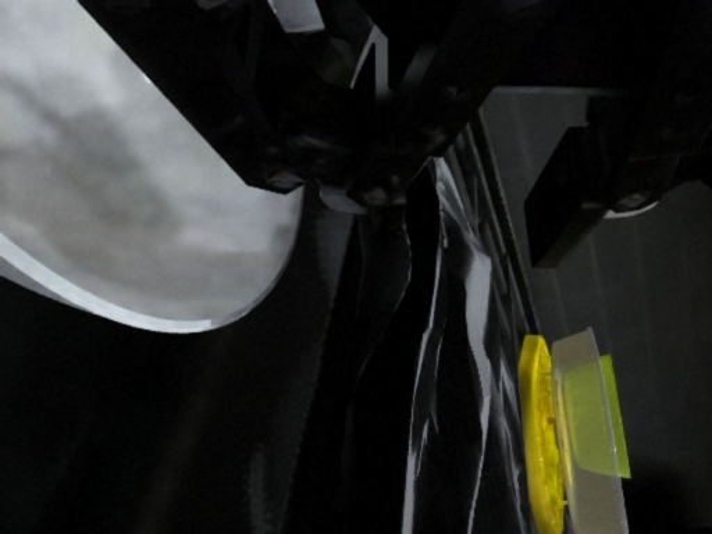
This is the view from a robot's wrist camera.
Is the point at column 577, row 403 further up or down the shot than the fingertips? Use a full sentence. The point at column 577, row 403 is further down in the shot.
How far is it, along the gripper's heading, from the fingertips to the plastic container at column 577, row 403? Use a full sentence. The along-axis distance from the fingertips to the plastic container at column 577, row 403 works out to 0.319 m.
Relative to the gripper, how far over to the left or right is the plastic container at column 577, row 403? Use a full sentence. The left/right displacement of the plastic container at column 577, row 403 relative to the tool tip is 0.152 m right.
